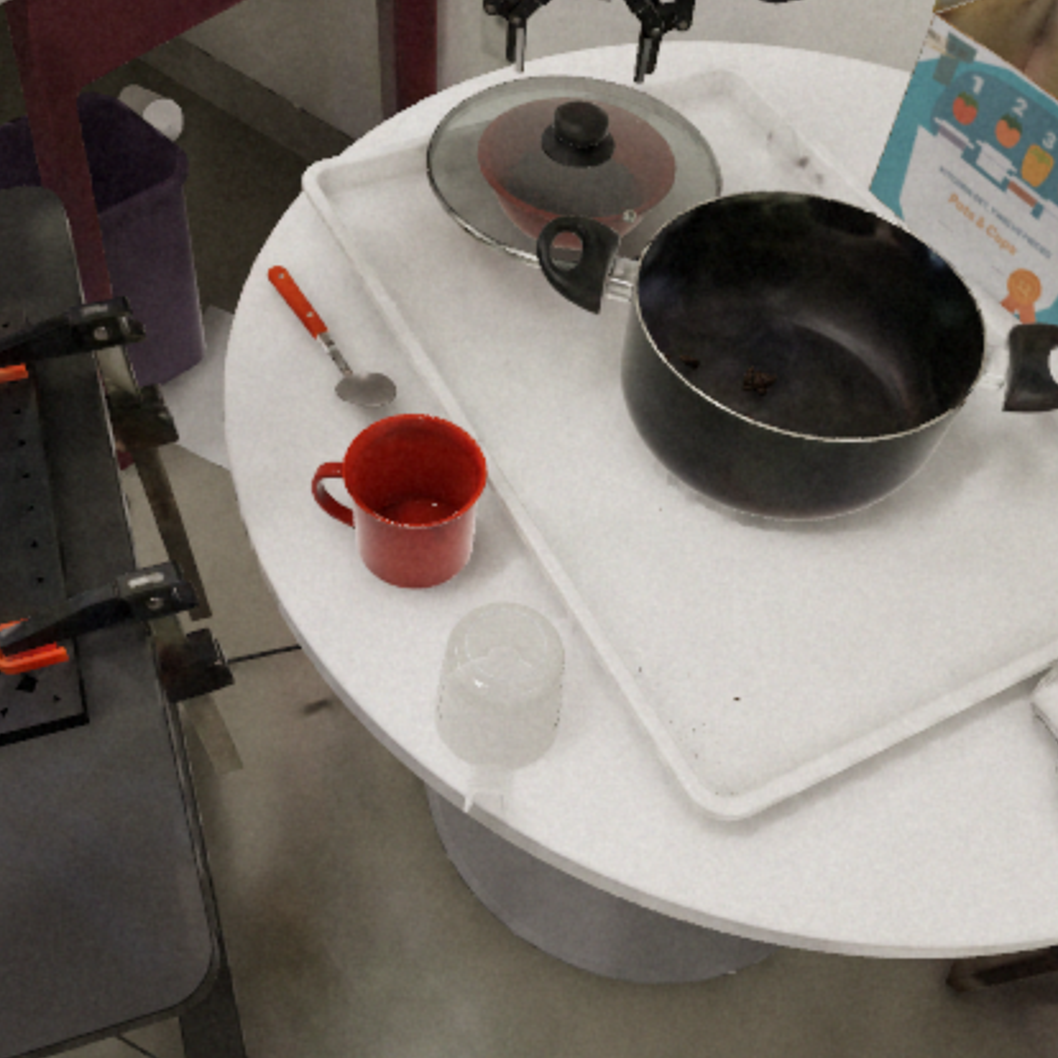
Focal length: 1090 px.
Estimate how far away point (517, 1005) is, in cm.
133.0
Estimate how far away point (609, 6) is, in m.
1.509
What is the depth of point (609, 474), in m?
0.797
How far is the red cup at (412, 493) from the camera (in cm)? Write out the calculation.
Real size ≈ 10.9 cm
Edge pixels: (361, 432), (467, 560)
Size in the image = sqrt((467 - 361)^2 + (560 - 432)^2) = 166 px
Distance = focal length * real size / size in the image = 1090 * 10.9 / 166 = 71.6 cm
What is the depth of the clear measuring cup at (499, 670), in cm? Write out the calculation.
Real size ≈ 11.3 cm
Edge pixels: (494, 796), (503, 600)
Size in the image = sqrt((503 - 494)^2 + (796 - 600)^2) = 196 px
Distance = focal length * real size / size in the image = 1090 * 11.3 / 196 = 62.8 cm
